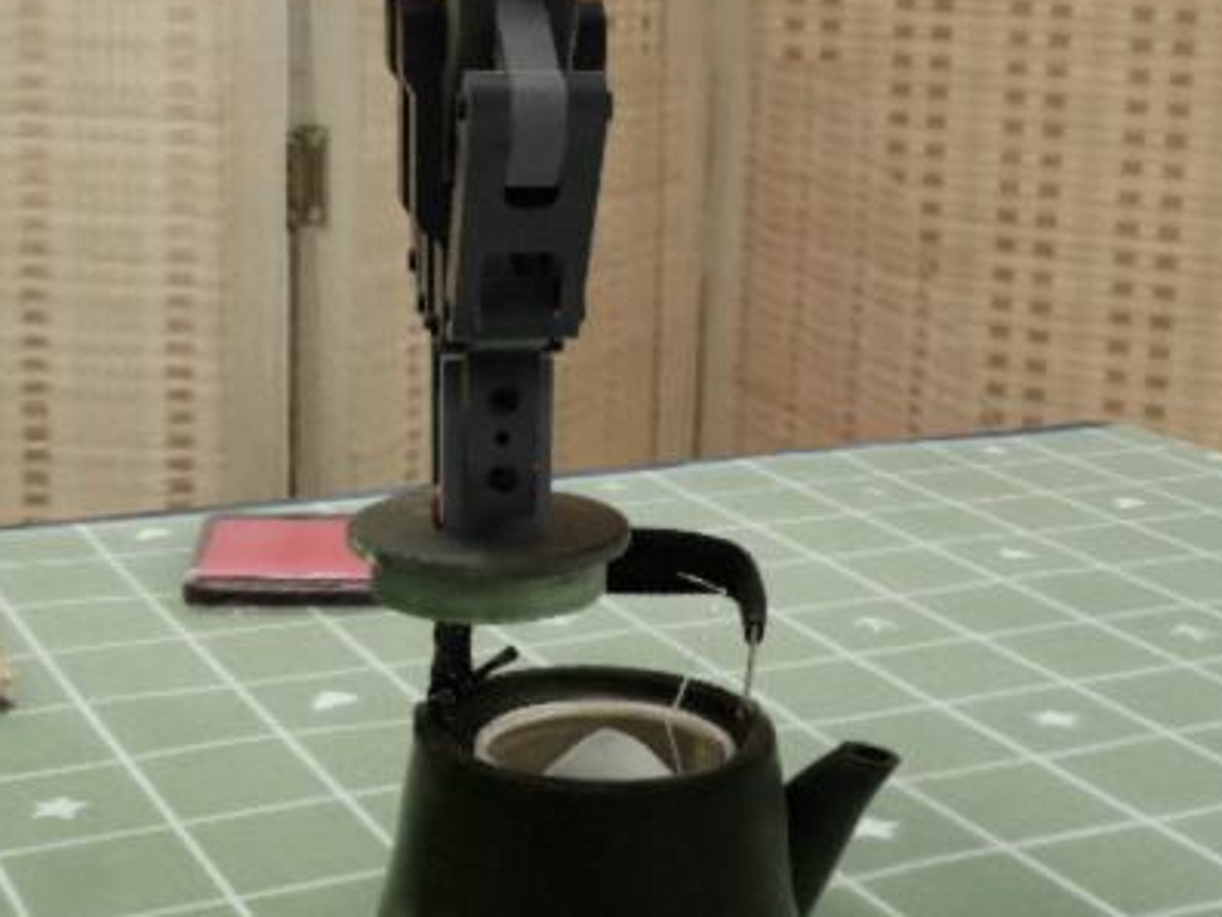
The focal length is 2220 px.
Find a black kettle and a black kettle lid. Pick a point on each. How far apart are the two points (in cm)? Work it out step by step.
Black kettle: pixel (521, 884), depth ≈ 44.3 cm
Black kettle lid: pixel (417, 576), depth ≈ 44.2 cm
Difference across the image ≈ 6.5 cm
Depth difference = 44.3 - 44.2 = 0.1 cm
Total distance = √(difference across the image² + depth difference²) = √(6.5² + 0.1²) = 6.5 cm
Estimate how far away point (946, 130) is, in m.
1.295
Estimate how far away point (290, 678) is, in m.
0.680
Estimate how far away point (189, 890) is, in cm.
52.8
